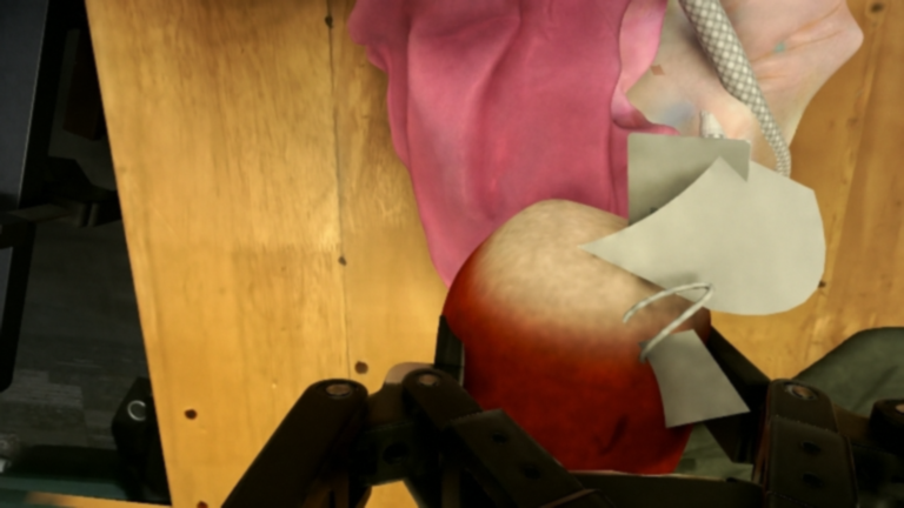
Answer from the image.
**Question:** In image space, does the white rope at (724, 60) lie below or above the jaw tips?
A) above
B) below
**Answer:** A

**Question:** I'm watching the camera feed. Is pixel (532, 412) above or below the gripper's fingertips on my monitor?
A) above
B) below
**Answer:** B

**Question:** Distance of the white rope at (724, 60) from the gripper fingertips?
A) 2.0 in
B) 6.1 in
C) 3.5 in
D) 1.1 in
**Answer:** B

